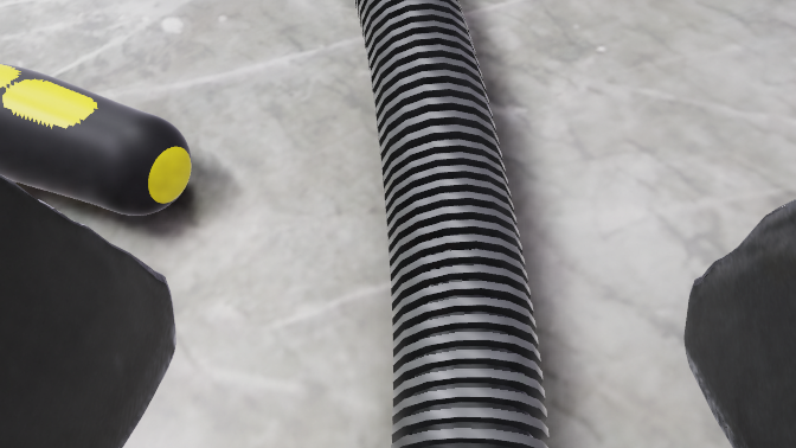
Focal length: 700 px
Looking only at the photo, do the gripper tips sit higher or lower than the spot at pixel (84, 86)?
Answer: Lower
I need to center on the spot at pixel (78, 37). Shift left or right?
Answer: Left
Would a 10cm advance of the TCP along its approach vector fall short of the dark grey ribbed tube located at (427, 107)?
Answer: No
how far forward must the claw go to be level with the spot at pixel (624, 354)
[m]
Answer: 0.030m
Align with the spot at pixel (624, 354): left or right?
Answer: Right
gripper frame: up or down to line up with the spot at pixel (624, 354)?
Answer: Down
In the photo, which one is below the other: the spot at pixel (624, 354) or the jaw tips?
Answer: The spot at pixel (624, 354)
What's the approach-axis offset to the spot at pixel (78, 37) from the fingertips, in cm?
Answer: 13.0cm
